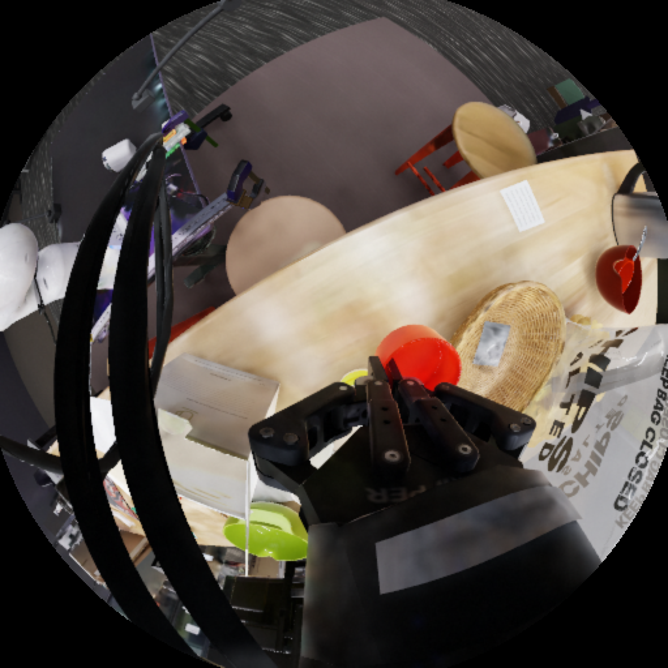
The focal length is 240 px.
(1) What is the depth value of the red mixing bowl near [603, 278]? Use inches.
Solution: Roughly 9 in from the viewpoint.
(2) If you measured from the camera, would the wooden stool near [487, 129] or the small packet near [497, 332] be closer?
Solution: Looks like the small packet.
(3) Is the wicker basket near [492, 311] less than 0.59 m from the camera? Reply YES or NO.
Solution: YES
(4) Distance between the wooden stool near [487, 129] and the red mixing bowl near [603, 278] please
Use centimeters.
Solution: 56 cm or so.
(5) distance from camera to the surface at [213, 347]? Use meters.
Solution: Its depth is about 0.31 m.
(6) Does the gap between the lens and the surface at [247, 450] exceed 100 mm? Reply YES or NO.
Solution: YES
